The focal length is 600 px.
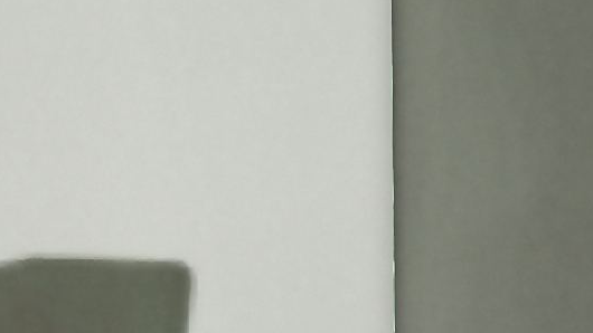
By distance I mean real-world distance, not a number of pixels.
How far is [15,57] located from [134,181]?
0.029 m

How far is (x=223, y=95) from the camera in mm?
108

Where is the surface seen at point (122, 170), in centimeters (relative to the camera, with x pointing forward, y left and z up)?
(11.0, 3.2, -0.1)

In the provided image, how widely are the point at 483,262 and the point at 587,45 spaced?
1.44 inches

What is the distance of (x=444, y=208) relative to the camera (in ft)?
0.330

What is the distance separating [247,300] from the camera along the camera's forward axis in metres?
0.115

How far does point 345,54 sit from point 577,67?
42 mm

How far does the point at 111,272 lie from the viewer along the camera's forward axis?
0.113 m

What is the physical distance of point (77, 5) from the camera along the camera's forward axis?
0.105m

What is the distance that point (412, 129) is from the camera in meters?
0.105

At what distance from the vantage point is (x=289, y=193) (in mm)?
111

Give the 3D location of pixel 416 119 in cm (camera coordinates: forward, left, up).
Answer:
(10.4, -2.1, 0.8)

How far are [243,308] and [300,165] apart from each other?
30 millimetres

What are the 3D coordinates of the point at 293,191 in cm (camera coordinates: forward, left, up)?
(11.1, 0.1, -0.5)

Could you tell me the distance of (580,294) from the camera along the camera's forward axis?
80mm

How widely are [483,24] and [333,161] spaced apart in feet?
0.118

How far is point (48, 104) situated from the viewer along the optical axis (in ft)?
0.353
